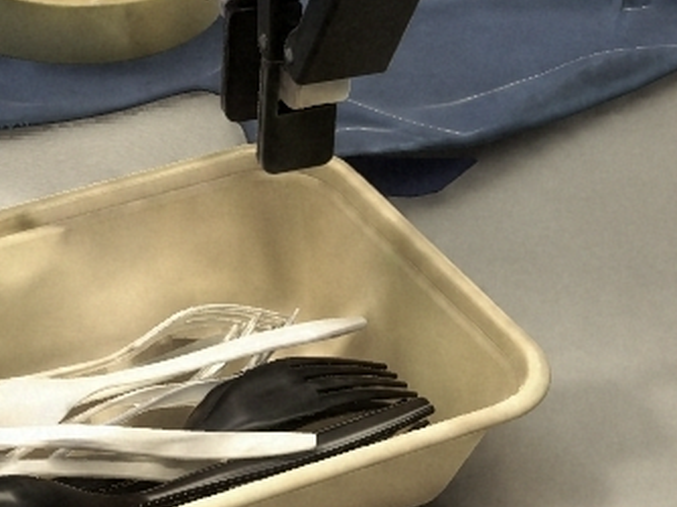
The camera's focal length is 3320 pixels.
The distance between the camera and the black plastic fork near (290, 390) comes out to 95.7cm.
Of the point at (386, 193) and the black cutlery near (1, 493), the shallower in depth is the black cutlery near (1, 493).
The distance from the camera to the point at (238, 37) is 95.0cm.
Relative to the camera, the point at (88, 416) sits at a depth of 96.2cm.
